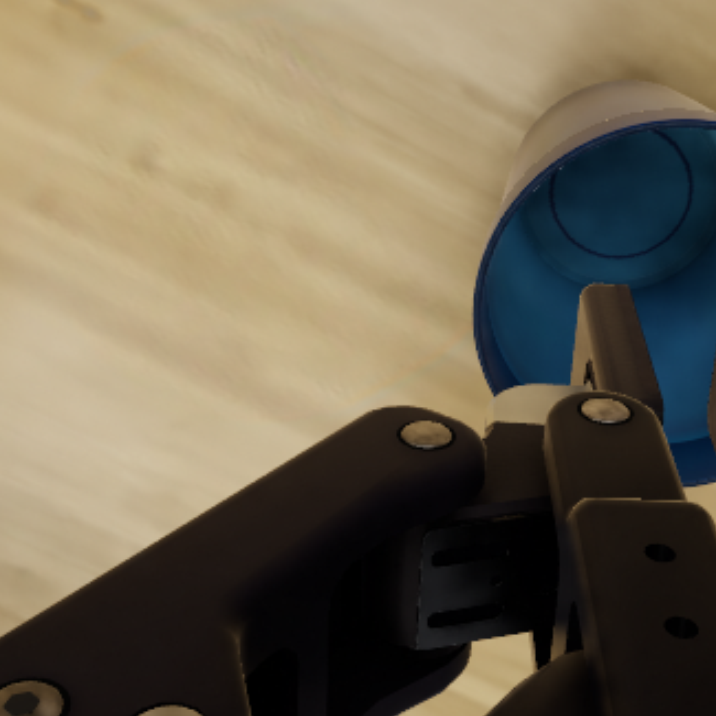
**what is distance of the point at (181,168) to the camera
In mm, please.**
It's about 314 mm away.

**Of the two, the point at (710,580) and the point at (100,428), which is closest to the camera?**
The point at (710,580) is closer to the camera.

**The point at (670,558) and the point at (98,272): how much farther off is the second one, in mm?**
That's about 231 mm.

